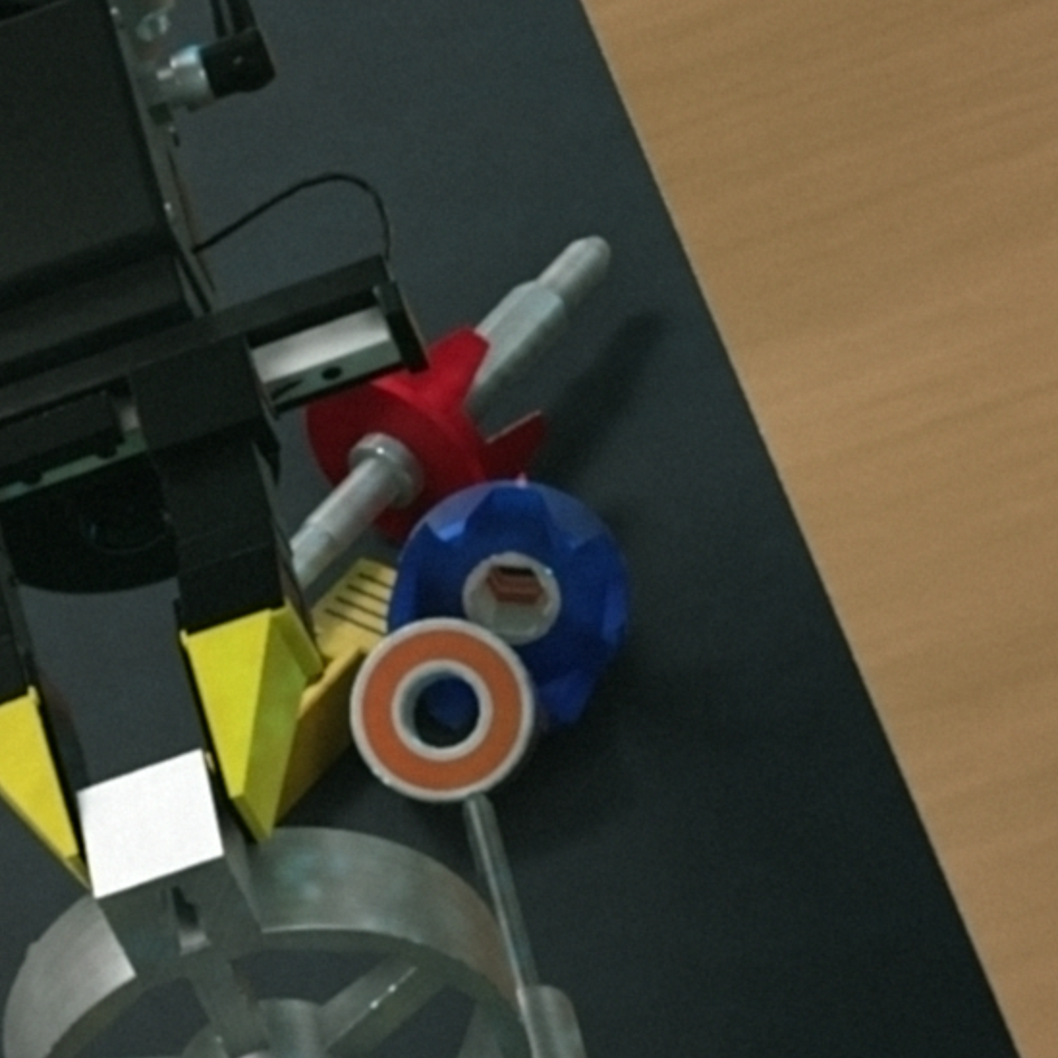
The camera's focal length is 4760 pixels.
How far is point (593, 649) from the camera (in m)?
1.170
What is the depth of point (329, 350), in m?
0.891
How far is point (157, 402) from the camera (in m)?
0.883
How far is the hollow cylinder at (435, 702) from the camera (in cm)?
112.7
